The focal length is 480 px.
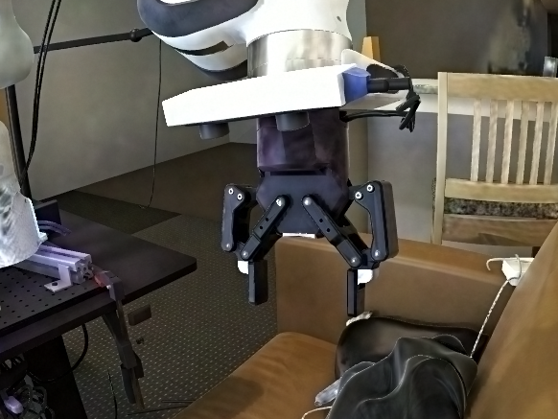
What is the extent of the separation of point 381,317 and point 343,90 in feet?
2.535

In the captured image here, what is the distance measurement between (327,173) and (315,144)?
26mm

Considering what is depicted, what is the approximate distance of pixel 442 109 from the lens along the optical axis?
126.5 cm

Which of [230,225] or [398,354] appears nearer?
[230,225]

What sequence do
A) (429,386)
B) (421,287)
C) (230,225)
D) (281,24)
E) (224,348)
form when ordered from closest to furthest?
(281,24) → (230,225) → (429,386) → (421,287) → (224,348)

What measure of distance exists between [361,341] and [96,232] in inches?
24.87

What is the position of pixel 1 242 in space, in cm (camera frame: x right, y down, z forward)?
(-44.4, 5.4, 67.5)

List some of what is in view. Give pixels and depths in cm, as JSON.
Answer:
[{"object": "wooden seat", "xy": [514, 201], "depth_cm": 128.0}]

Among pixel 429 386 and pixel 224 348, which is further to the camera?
pixel 224 348

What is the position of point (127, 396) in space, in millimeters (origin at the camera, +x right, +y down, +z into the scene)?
(-288, 360, 838)

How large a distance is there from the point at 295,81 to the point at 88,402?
160.6 cm

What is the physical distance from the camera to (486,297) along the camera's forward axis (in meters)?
0.843

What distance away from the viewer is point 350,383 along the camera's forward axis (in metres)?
0.596

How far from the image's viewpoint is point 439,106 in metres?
1.264

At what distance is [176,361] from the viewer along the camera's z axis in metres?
1.756

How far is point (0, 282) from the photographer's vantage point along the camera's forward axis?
762 millimetres

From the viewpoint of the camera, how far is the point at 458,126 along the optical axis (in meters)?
2.116

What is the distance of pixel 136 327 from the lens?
1.999 m
